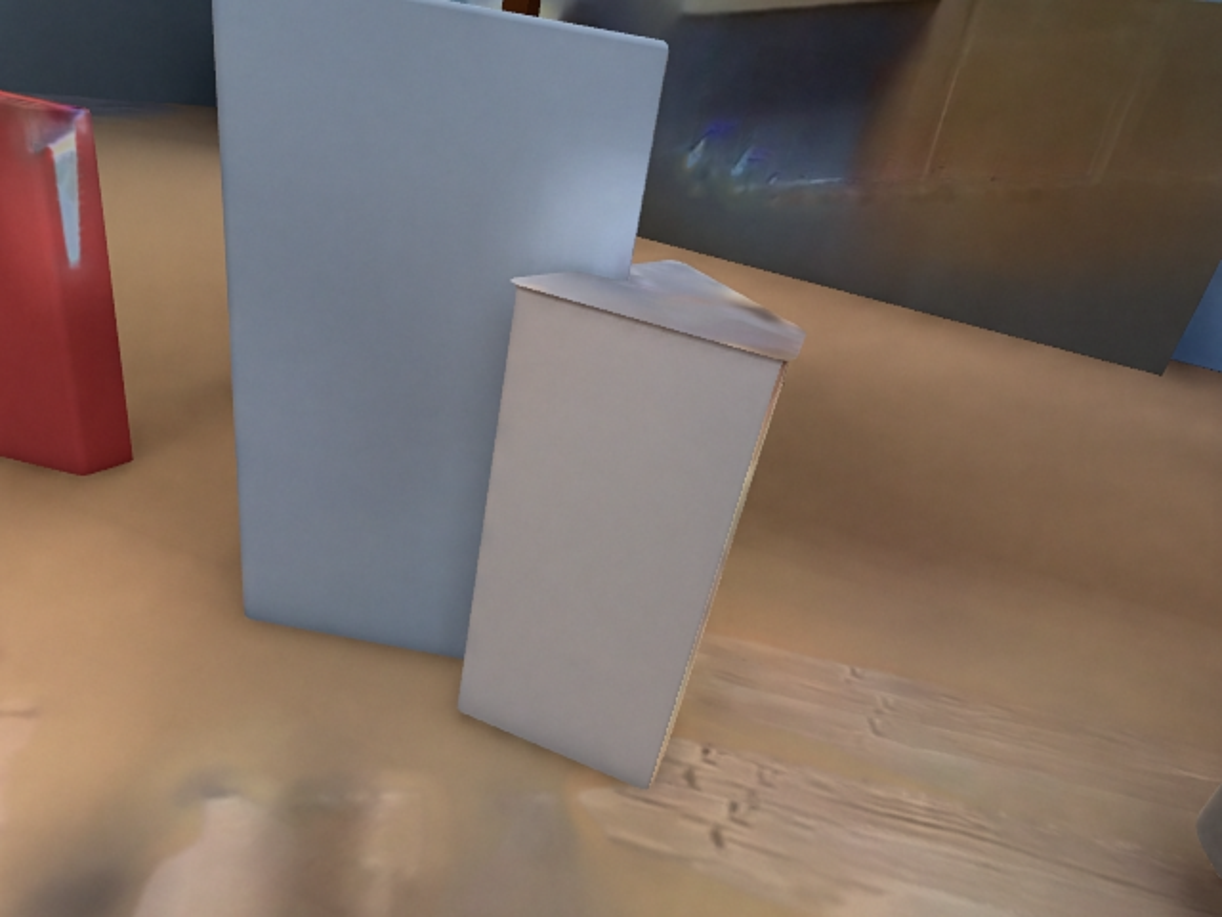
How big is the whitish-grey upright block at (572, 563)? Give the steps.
True size ≈ 30.7 cm
Endpoints: (514, 735), (674, 262)
Apparent size = √((674 - 514)² + (735 - 262)²) = 499 px
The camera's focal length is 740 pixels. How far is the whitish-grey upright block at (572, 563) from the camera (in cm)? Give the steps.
Distance from the camera = focal length · true size / apparent size = 740 · 30.7 / 499 = 45.5 cm
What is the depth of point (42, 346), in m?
0.607
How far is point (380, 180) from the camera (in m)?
0.397
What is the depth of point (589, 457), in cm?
38.2
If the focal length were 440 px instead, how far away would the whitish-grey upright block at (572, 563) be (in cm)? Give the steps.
Distance from the camera = focal length · true size / apparent size = 440 · 30.7 / 499 = 27.1 cm
